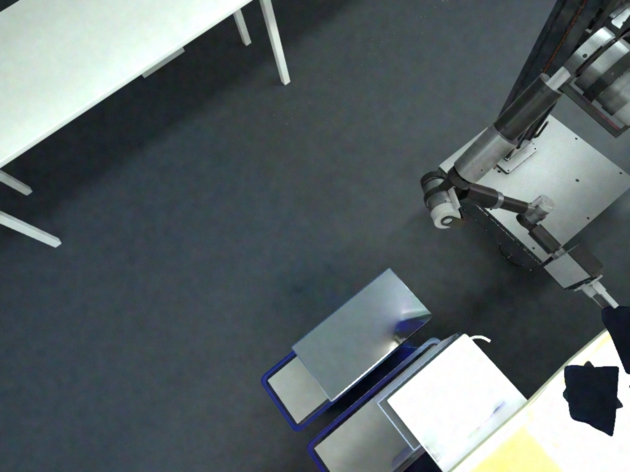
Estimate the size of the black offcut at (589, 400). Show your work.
True size ≈ 13.5 cm
Edge pixels: (589, 425), (591, 367)
Size in the image = sqrt((591 - 589)^2 + (425 - 367)^2) = 58 px
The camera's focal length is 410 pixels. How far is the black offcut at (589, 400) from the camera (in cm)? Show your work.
Depth = focal length * true size / size in the image = 410 * 13.5 / 58 = 95.4 cm
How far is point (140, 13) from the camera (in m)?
1.605
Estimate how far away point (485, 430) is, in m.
1.069
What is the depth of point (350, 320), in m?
1.331
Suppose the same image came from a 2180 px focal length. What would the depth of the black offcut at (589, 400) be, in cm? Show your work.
Depth = focal length * true size / size in the image = 2180 * 13.5 / 58 = 507.4 cm
